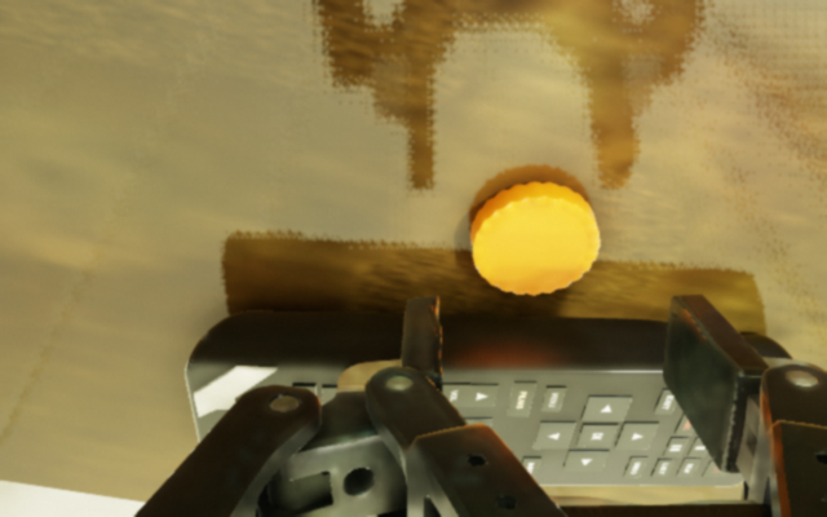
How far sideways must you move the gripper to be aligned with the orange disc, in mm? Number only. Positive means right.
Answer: 4
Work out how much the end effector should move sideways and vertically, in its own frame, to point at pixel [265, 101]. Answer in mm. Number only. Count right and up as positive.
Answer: [-65, 50]
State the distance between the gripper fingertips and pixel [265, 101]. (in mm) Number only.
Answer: 83
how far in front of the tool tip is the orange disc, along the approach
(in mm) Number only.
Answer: 20
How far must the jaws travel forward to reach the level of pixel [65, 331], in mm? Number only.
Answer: 39
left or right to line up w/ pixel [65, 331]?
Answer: left
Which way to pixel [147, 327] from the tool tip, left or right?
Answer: left
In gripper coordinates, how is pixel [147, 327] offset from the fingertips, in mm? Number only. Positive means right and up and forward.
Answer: [-109, -18, 39]
